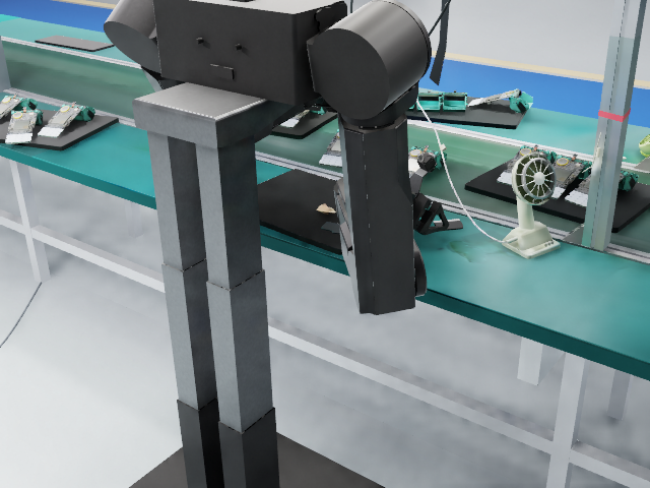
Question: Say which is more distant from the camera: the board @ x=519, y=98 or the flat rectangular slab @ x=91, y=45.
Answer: flat rectangular slab

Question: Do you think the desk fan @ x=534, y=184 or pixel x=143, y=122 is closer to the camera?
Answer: pixel x=143, y=122

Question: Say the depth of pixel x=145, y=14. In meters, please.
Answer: 1.15

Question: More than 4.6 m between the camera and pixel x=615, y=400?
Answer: Nope.

